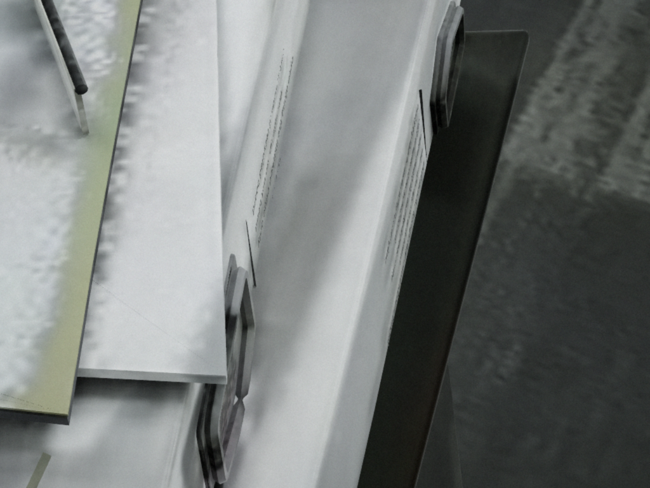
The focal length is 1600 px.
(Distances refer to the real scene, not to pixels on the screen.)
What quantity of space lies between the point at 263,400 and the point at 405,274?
0.168 m

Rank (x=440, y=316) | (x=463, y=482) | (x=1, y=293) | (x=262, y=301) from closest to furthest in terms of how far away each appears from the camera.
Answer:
(x=1, y=293) → (x=262, y=301) → (x=440, y=316) → (x=463, y=482)

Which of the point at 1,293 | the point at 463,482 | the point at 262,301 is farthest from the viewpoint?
the point at 463,482

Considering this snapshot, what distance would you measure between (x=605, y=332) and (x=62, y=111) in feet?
2.597

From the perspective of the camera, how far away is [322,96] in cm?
45.8

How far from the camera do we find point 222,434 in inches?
14.86

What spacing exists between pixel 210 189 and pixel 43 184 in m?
0.038

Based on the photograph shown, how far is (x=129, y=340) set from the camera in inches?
13.18

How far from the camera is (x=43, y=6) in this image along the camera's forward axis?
0.382 m

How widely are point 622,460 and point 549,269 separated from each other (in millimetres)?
167

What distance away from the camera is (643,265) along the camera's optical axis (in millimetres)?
1158

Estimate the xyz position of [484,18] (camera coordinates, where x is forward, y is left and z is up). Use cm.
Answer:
(133.7, -13.3, 18.8)

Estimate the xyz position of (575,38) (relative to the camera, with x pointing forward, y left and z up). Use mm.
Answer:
(1317, -206, 169)

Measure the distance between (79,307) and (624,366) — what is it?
81.0cm

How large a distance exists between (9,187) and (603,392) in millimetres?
780

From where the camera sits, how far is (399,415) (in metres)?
0.512

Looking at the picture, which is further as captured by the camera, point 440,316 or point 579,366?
point 579,366

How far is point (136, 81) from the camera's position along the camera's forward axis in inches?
15.35

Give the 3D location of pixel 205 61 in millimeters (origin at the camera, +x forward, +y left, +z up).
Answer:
(394, 30, 45)

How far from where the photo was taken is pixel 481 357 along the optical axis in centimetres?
110.9

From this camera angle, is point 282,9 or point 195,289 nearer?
point 195,289

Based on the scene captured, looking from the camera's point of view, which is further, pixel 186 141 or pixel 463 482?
pixel 463 482

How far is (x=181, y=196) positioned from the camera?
362 mm
